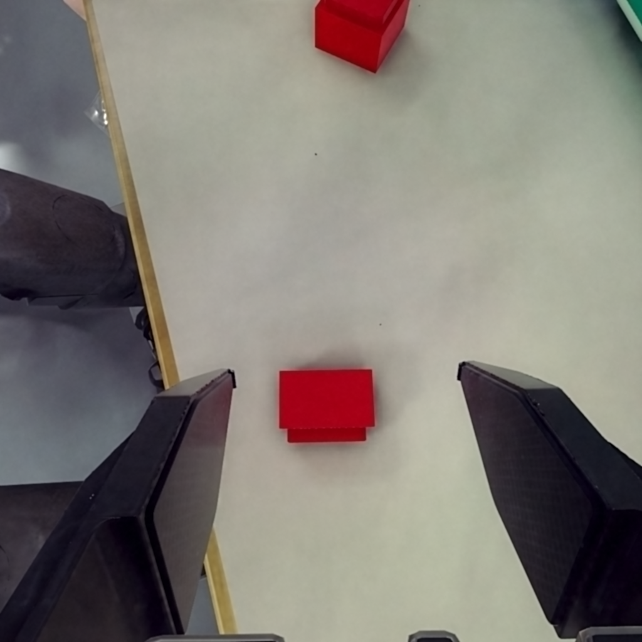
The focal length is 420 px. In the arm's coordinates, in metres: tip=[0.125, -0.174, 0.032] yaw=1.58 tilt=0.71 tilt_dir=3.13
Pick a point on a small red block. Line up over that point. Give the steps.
Small red block: pixel (345, 407)
Where the gripper would land: (335, 395)
Gap right in the image: about 0.003 m
Gap up in the image: about -0.004 m
Image right, in the arm's axes = (cos(yaw), sin(yaw)) = (cos(1.58), sin(1.58)) = (-0.009, 1.000)
Image up, in the arm's axes = (-sin(yaw), cos(yaw)) = (-1.000, -0.009)
Move = gap right * image right + gap up * image up = 0.003 * (-0.009, 1.000) + (-0.004) * (-1.000, -0.009) = (0.004, 0.003) m
Target = tip + move = (0.125, -0.174) + (0.004, 0.003) = (0.129, -0.171) m
Length of the move = sqrt(0.004^2 + 0.003^2) = 0.005 m
Lined up to begin with (within 0.02 m)? 0.005 < 0.02, so yes
